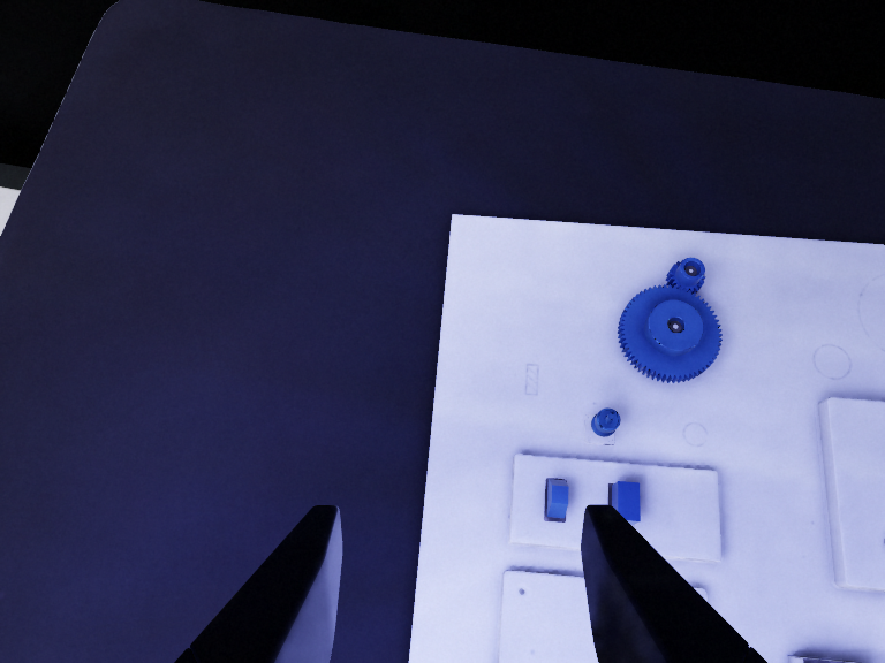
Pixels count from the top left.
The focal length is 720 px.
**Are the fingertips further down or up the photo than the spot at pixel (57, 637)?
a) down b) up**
b

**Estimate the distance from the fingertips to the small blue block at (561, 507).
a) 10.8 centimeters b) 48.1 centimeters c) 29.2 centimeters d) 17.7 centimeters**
c

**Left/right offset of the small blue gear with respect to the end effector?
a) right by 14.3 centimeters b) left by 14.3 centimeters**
a

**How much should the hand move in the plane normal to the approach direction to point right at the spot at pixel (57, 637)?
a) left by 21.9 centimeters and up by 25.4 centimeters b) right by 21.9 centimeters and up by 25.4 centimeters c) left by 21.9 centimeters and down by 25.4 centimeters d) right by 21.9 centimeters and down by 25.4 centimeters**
c

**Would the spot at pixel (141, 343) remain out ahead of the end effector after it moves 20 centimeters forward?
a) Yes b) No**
a

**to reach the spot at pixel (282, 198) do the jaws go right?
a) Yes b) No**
b

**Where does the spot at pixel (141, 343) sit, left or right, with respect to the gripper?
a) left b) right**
a

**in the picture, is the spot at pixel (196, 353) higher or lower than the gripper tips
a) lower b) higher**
b

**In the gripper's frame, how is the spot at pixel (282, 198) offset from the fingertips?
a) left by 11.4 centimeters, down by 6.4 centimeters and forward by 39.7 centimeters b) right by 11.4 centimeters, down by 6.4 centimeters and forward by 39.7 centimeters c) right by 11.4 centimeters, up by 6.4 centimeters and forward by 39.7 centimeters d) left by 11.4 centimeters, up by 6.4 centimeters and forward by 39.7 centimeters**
a

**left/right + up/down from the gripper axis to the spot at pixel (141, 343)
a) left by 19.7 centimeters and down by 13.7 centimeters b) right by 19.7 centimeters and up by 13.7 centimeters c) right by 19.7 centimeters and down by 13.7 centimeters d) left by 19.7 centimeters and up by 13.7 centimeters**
a

